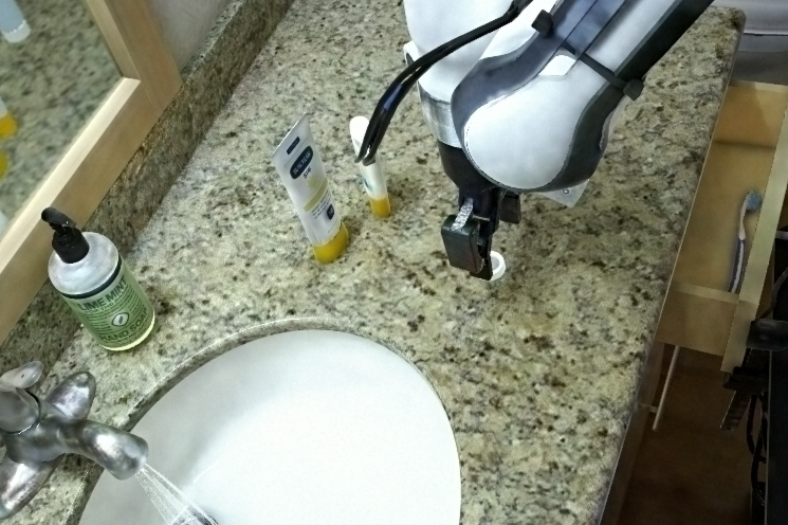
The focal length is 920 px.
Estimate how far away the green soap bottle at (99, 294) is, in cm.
86.7
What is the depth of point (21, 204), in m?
0.881
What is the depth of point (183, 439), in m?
1.005
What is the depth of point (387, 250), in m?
0.949
